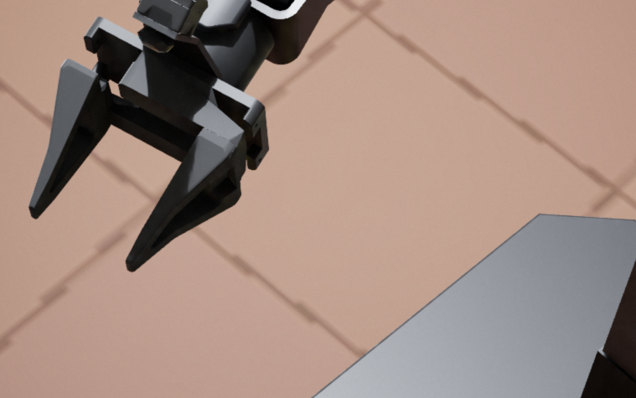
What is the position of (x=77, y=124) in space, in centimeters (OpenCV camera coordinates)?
(-12.4, -3.8, 141.1)

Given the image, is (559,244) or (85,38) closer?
(85,38)

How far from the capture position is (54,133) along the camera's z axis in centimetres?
140.8

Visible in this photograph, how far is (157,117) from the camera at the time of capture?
4.753 ft

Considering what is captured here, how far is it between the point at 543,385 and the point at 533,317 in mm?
69

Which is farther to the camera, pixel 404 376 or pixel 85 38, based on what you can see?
pixel 404 376

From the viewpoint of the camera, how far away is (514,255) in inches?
95.02

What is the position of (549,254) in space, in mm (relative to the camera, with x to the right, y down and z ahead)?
(204, 49, 2418)

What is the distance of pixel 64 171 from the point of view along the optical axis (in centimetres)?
143.2

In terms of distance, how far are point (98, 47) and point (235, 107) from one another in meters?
0.08

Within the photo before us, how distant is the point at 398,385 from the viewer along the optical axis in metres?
2.32

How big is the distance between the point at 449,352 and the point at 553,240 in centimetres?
15.6

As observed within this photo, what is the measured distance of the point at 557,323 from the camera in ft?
7.80

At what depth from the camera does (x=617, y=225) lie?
8.017 feet

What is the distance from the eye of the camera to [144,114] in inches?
57.07

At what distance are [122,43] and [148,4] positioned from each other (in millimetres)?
77

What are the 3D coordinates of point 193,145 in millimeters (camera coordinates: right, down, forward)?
(-63, -27, 1392)

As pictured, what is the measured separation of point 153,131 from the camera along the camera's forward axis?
144.6 centimetres

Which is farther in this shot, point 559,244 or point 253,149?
point 559,244

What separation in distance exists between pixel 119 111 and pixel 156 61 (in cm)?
5.3

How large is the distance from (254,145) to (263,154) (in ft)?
0.04
